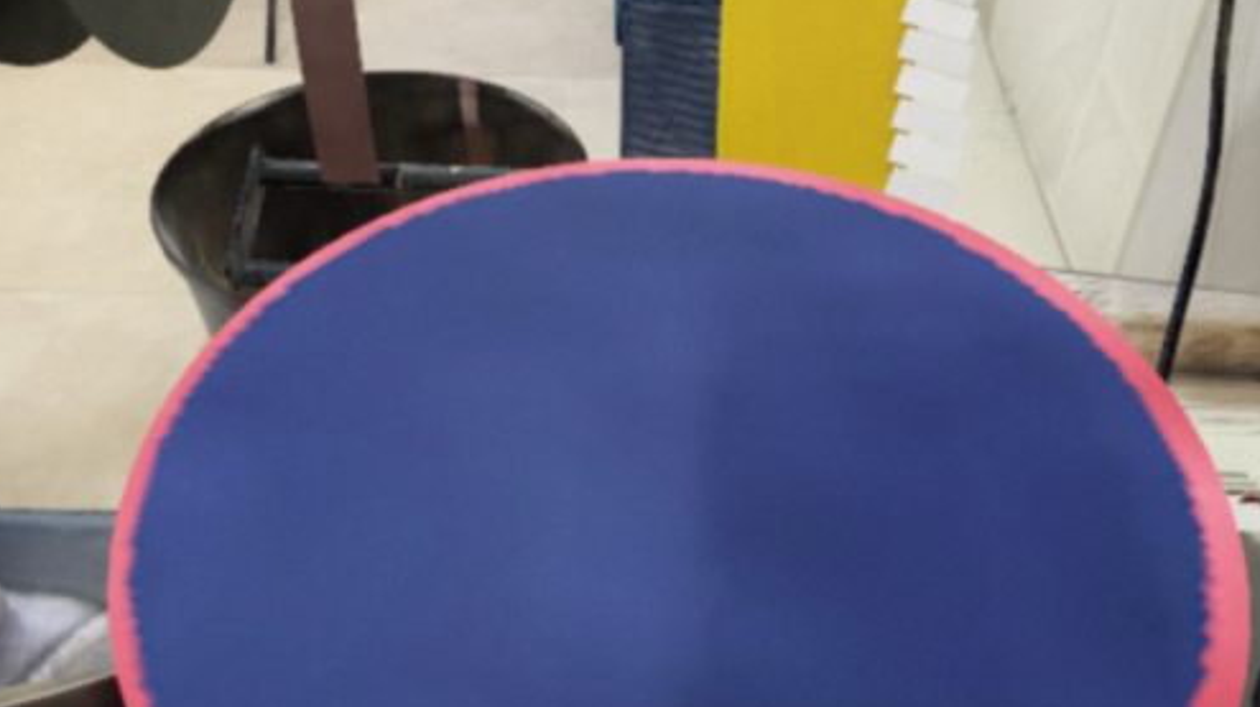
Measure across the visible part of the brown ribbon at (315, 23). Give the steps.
Real size ~ 3.8 cm
Edges: (293, 27), (356, 18)
Apparent size = sqrt((356 - 293)**2 + (27 - 18)**2) = 64 px
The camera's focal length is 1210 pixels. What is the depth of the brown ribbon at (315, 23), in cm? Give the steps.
Depth = focal length * real size / apparent size = 1210 * 3.8 / 64 = 71.8 cm
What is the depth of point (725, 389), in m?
0.116
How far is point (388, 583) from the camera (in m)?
0.098
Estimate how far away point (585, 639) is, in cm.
9.4
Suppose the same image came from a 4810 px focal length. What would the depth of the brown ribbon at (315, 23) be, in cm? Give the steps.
Depth = focal length * real size / apparent size = 4810 * 3.8 / 64 = 285.6 cm
